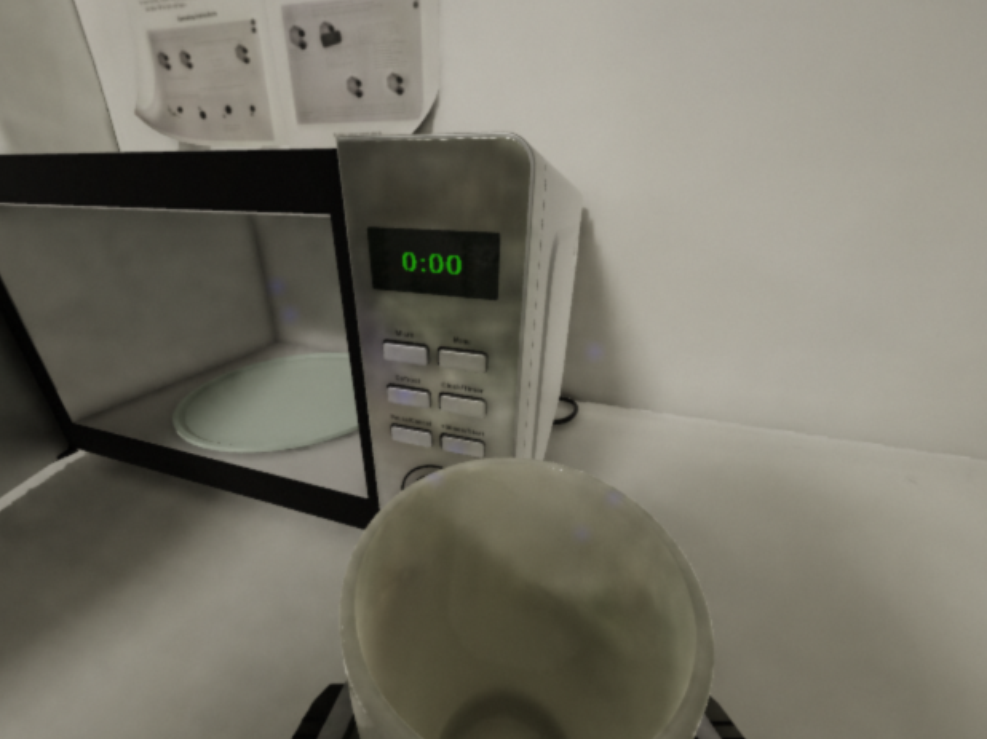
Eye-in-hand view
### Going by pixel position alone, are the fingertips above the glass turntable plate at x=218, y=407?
Nope.

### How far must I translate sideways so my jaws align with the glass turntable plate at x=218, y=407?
261 mm to the left.

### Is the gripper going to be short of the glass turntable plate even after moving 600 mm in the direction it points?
Nope.

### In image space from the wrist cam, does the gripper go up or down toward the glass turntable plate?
Up.

